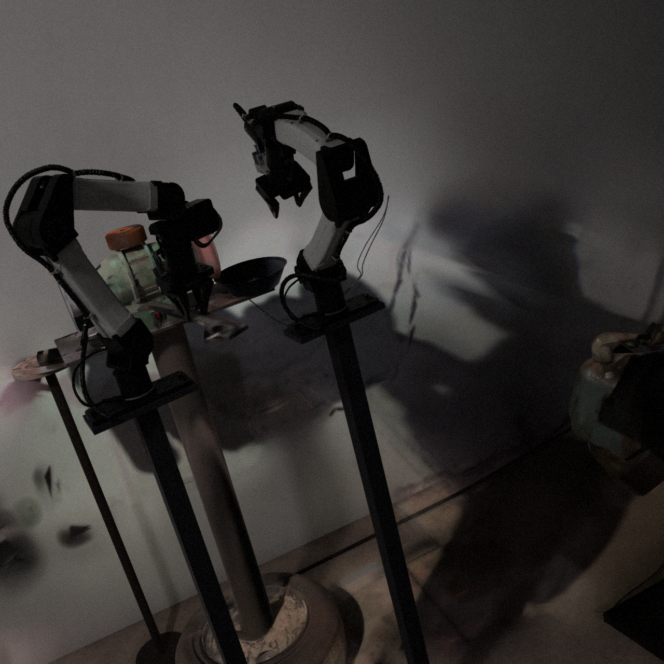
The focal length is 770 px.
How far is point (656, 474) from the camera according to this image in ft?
6.496

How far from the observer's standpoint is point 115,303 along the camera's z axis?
1391 mm

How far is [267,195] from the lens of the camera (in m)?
1.614

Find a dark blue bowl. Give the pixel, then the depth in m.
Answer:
(262, 267), 2.043 m

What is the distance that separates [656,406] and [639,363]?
4.74 inches

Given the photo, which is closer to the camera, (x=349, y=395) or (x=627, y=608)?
(x=349, y=395)

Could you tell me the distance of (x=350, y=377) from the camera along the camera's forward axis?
5.521 ft

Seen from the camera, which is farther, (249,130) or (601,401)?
(601,401)

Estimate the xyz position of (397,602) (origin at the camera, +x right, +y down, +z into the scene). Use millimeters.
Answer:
(163, 674, 1928)

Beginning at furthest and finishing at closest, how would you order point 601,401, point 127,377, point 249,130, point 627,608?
point 627,608, point 601,401, point 249,130, point 127,377

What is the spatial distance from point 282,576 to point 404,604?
2.193ft

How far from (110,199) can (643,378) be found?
1.310 metres

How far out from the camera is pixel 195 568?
1599 mm

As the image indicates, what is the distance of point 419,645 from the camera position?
198.7 centimetres

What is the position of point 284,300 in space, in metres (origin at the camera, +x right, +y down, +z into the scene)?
(-0.098, -0.065, 1.574)

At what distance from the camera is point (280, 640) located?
2.279 meters

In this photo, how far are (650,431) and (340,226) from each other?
1.024 m

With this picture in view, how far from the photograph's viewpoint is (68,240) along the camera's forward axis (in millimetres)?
1286
